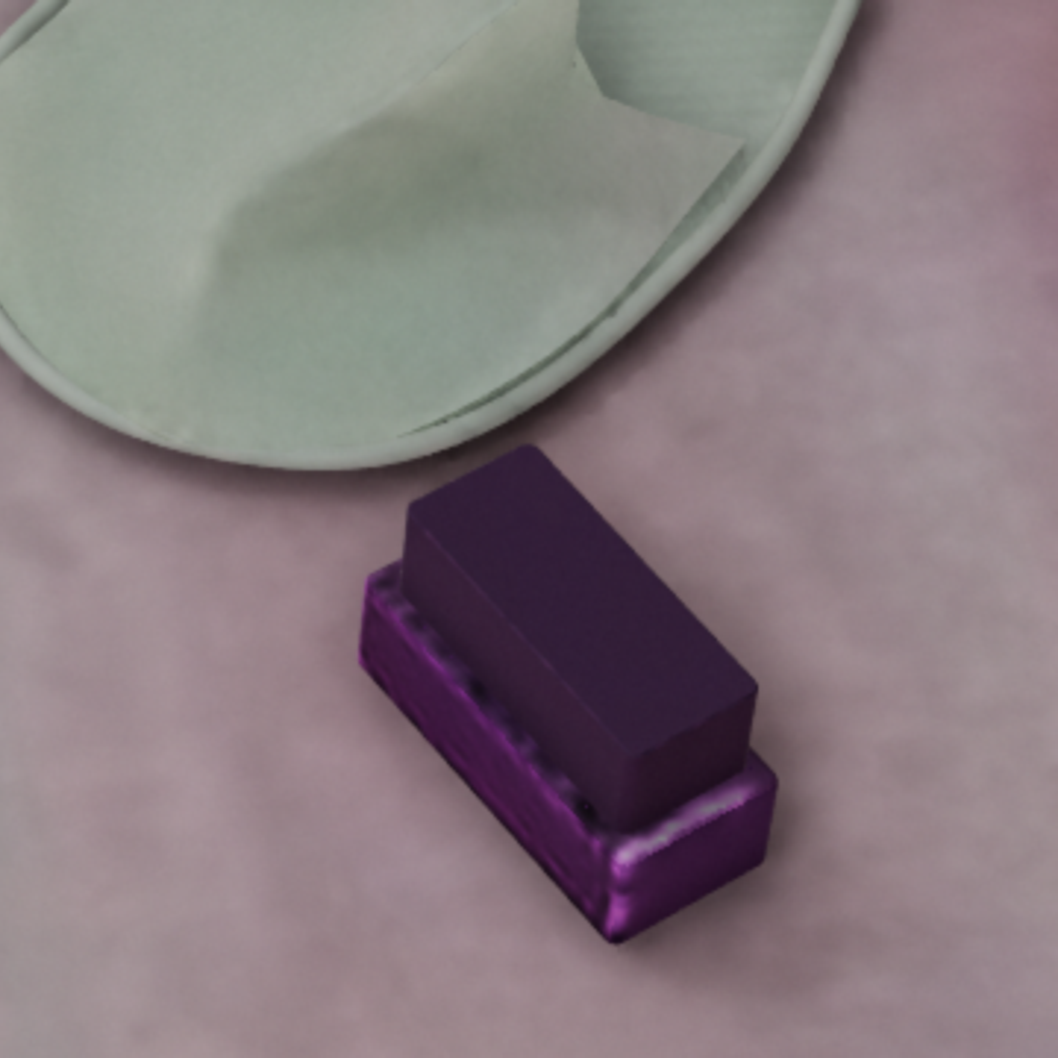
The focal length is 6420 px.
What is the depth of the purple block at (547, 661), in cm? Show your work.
Physical size ≈ 7.3 cm
Edges: (408, 505), (738, 875)
Size in pixels = sqrt((738 - 408)^2 + (875 - 505)^2) = 496 px
Depth = focal length * physical size / size in pixels = 6420 * 7.3 / 496 = 94.5 cm
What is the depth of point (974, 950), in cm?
95.1
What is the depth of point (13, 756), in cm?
95.7
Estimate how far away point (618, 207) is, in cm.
102.6
